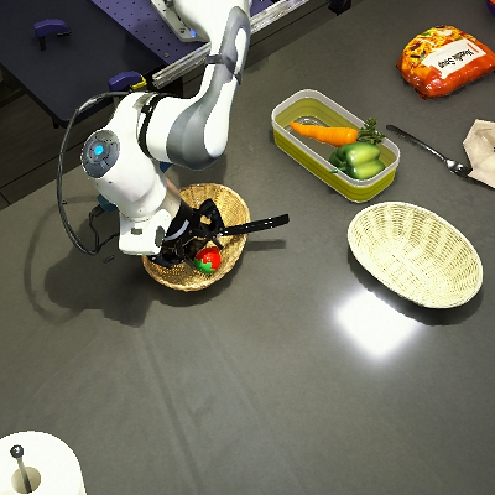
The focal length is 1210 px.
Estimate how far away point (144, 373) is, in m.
1.925
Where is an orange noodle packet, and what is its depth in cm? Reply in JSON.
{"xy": [449, 67], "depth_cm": 222.0}
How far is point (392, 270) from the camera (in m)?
1.993
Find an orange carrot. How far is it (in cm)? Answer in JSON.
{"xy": [324, 135], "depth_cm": 214.8}
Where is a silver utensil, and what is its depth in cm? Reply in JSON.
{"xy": [454, 167], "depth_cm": 211.8}
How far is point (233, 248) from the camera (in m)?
2.023
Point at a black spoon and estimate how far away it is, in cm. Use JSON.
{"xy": [229, 230], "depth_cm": 201.6}
